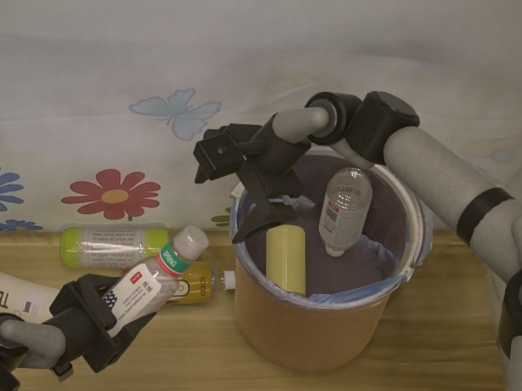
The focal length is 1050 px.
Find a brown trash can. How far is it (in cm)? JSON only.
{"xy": [293, 332], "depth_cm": 145.3}
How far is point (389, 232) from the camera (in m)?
1.495
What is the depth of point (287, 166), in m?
1.182
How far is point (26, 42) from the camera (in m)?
1.249
